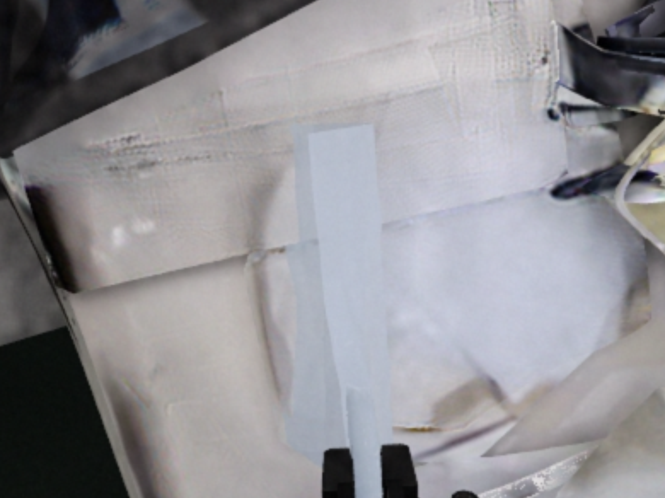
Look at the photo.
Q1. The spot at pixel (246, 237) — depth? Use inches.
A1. 11.8 in

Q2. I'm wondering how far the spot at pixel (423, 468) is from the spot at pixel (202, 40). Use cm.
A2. 27.4 cm

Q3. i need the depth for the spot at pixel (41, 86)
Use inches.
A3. 9.5 in

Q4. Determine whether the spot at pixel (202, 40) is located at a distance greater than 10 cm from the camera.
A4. yes

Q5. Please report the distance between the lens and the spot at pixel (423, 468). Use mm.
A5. 332 mm

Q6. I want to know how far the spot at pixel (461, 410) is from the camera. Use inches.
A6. 12.8 in

